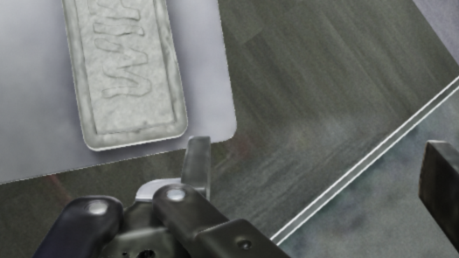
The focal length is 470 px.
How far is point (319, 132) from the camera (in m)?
1.30
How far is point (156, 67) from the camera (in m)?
0.23
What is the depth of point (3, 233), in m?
1.14
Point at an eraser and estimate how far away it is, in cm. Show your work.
Location: (138, 45)
Edge pixels: (65, 23), (166, 6)
Apparent size = sqrt((166 - 65)^2 + (23 - 6)^2) = 102 px
Actual size: about 4.8 cm
Distance = focal length * actual size / apparent size = 470 * 4.8 / 102 = 22.1 cm
